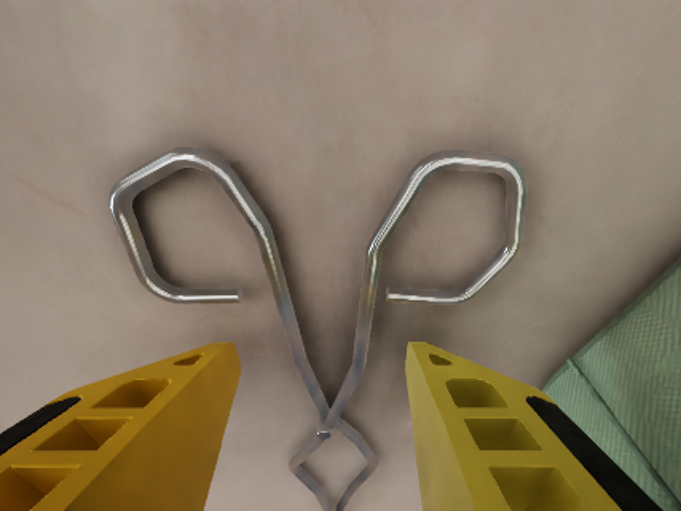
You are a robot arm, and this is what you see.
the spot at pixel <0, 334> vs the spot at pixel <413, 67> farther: spot at pixel <0, 334>
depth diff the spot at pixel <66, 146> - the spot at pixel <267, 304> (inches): -1.0
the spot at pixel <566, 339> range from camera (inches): 4.3
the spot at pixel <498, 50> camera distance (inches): 2.5
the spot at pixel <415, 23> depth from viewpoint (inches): 2.4
